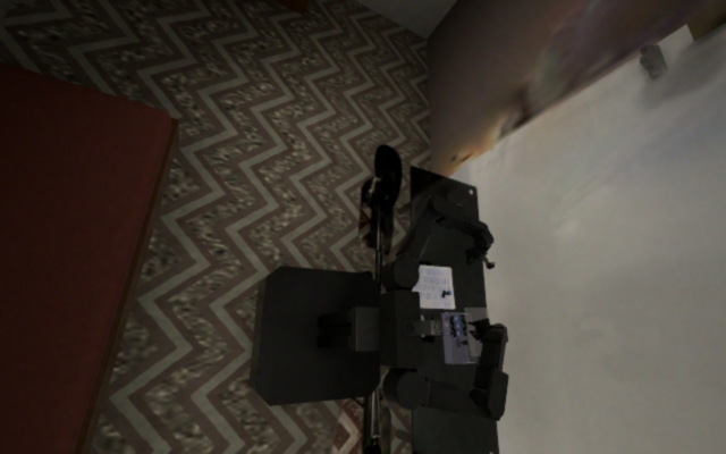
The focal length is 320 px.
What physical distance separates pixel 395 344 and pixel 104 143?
52.40 inches

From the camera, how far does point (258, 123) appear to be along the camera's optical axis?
2.01m

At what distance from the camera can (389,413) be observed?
1844 mm

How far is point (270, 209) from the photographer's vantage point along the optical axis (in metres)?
1.88

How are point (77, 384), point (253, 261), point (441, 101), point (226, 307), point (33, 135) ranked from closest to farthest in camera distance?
1. point (77, 384)
2. point (33, 135)
3. point (226, 307)
4. point (253, 261)
5. point (441, 101)

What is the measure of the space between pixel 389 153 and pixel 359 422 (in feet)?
5.64

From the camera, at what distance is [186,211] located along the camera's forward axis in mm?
1672

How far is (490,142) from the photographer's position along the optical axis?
205.1 cm

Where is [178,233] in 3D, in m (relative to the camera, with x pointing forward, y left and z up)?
(1.626, 0.926, -0.031)

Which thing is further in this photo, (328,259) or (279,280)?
(328,259)

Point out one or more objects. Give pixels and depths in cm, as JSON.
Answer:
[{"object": "clear plastic stamp organiser box", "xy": [458, 355], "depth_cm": 158.2}]

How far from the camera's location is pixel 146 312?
147.1cm

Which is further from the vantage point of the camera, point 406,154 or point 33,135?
point 406,154

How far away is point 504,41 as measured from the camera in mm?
2121

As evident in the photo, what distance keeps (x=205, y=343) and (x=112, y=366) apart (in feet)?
1.17

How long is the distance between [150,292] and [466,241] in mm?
1638

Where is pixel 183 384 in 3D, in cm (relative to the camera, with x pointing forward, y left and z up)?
(145.4, 80.8, -70.6)

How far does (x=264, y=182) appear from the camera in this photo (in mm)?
1915
